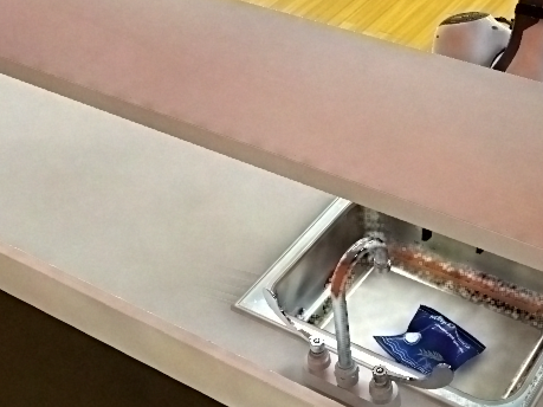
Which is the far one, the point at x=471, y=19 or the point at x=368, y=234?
The point at x=368, y=234.

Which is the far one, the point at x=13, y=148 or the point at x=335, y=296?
The point at x=13, y=148.

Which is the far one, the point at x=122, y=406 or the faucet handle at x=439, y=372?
The point at x=122, y=406.

